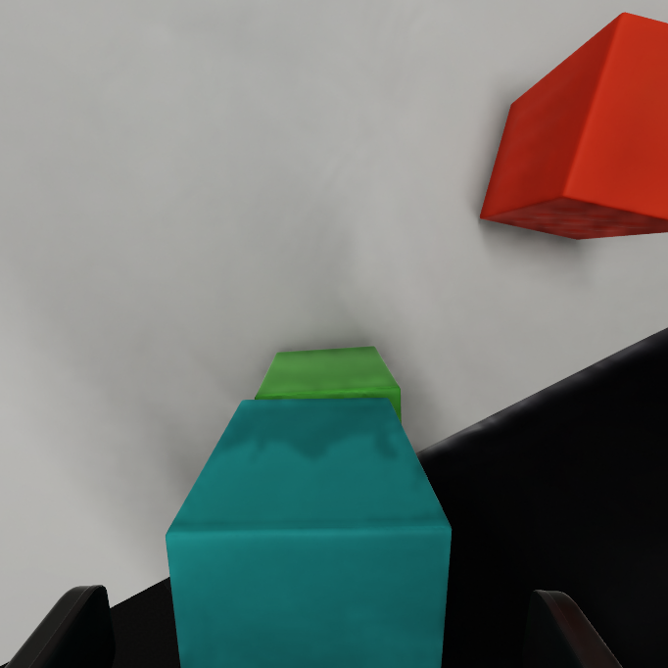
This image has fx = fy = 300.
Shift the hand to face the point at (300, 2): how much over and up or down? Slide 0.010 m left and 0.186 m up.
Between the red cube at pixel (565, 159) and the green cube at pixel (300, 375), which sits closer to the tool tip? The nearer one: the green cube.
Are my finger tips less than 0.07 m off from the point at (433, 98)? No.
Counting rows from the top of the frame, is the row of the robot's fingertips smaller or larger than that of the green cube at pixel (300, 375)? The row number is larger for the robot's fingertips.
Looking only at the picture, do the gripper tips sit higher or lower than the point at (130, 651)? The gripper tips are higher in the picture.
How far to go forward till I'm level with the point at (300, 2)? 0.098 m ahead.
